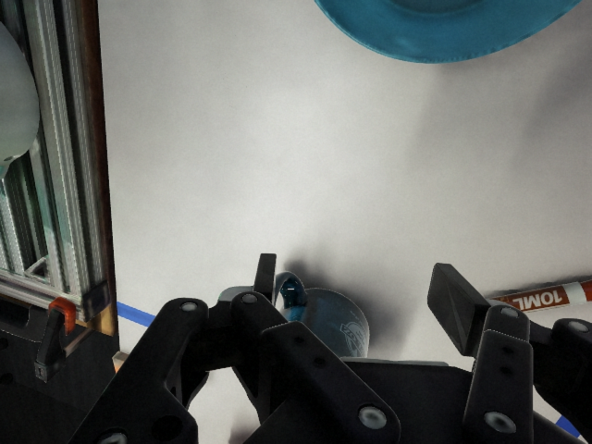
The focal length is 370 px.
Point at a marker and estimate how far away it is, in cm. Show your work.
Location: (558, 294)
Edge pixels: (536, 289), (540, 311)
Size in pixels = sqrt((540 - 536)^2 + (311 - 289)^2) = 22 px
Physical size ≈ 1.7 cm
Distance = focal length * physical size / size in pixels = 370 * 1.7 / 22 = 28.6 cm
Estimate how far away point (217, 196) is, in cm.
36.0
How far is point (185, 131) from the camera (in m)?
0.341
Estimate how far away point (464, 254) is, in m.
0.313
